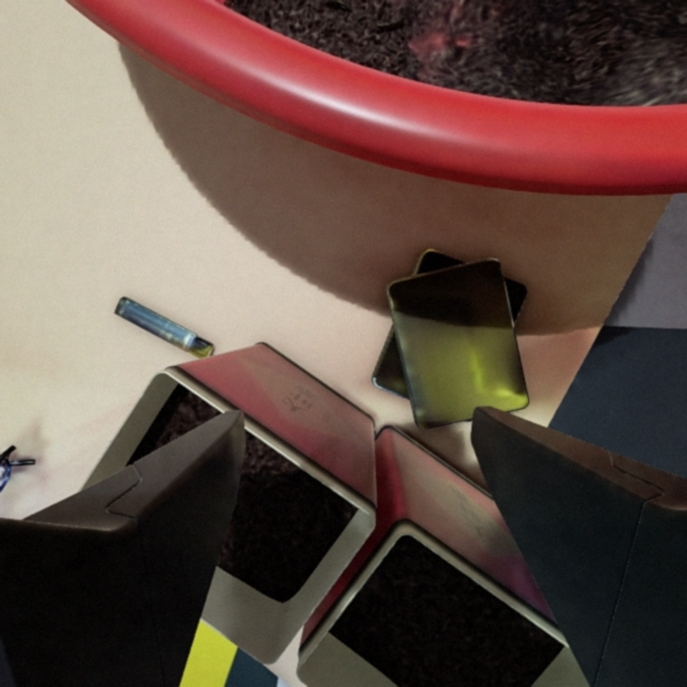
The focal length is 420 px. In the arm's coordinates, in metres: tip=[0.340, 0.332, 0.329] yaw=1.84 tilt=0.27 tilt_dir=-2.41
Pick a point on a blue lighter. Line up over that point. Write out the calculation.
Blue lighter: pixel (163, 326)
Going straight down, the gripper lands at: (366, 349)
Error right in the picture ~ -0.175 m
Error up in the picture ~ 0.021 m
Picture right, in the arm's axes = (cos(yaw), sin(yaw)) = (cos(1.84), sin(1.84)) = (-0.266, 0.964)
Picture up, in the arm's axes = (-sin(yaw), cos(yaw)) = (-0.964, -0.266)
Move = error right * picture right + error up * picture up = -0.175 * (-0.266, 0.964) + 0.021 * (-0.964, -0.266) = (0.026, -0.174) m
Goal = tip + move = (0.340, 0.332) + (0.026, -0.174) = (0.366, 0.158) m
Length of the move = sqrt(0.026**2 + (-0.174)**2) = 0.176 m
Lined up to begin with (within 0.02 m)? 0.176 >= 0.02, so no
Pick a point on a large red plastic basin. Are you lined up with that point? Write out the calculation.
Large red plastic basin: pixel (610, 134)
Going straight down, the gripper lands at: (366, 349)
Error right in the picture ~ 0.081 m
Error up in the picture ~ 0.089 m
Picture right, in the arm's axes = (cos(yaw), sin(yaw)) = (cos(1.84), sin(1.84)) = (-0.266, 0.964)
Picture up, in the arm's axes = (-sin(yaw), cos(yaw)) = (-0.964, -0.266)
Move = error right * picture right + error up * picture up = 0.081 * (-0.266, 0.964) + 0.089 * (-0.964, -0.266) = (-0.107, 0.054) m
Goal = tip + move = (0.340, 0.332) + (-0.107, 0.054) = (0.233, 0.386) m
Length of the move = sqrt((-0.107)**2 + 0.054**2) = 0.120 m
Lined up (within 0.02 m)? 0.120 >= 0.02, so no
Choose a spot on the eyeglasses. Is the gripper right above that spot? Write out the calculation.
Eyeglasses: pixel (6, 471)
Going straight down, the gripper lands at: (366, 349)
Error right in the picture ~ -0.322 m
Error up in the picture ~ -0.108 m
Picture right, in the arm's axes = (cos(yaw), sin(yaw)) = (cos(1.84), sin(1.84)) = (-0.266, 0.964)
Picture up, in the arm's axes = (-sin(yaw), cos(yaw)) = (-0.964, -0.266)
Move = error right * picture right + error up * picture up = -0.322 * (-0.266, 0.964) + (-0.108) * (-0.964, -0.266) = (0.190, -0.282) m
Goal = tip + move = (0.340, 0.332) + (0.190, -0.282) = (0.530, 0.050) m
Length of the move = sqrt(0.190**2 + (-0.282)**2) = 0.340 m
Lined up (within 0.02 m)? 0.340 >= 0.02, so no
